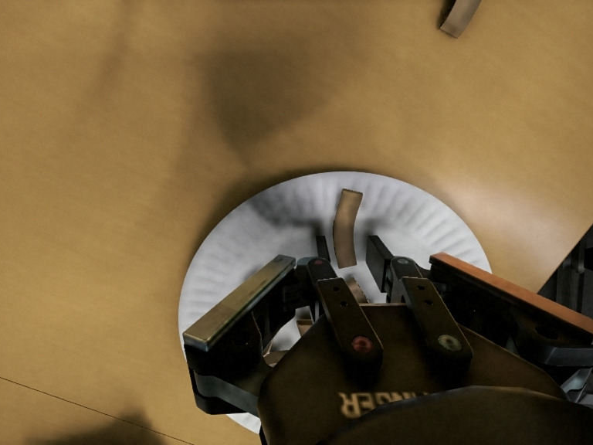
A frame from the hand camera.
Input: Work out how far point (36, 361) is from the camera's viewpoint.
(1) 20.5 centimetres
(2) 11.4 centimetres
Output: 1
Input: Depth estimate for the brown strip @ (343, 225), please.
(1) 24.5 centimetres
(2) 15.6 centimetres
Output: 2
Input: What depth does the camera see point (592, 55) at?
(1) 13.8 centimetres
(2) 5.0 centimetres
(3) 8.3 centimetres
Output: 1
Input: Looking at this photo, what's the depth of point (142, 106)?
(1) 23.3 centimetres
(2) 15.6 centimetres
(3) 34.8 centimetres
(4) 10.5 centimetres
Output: 2
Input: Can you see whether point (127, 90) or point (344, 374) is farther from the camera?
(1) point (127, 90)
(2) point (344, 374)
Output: 1
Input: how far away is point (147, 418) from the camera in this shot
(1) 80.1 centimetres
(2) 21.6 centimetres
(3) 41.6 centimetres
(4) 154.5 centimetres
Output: 2
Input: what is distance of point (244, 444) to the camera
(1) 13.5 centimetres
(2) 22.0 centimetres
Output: 2
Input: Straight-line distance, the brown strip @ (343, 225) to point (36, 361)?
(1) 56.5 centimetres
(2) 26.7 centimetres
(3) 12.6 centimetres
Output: 2
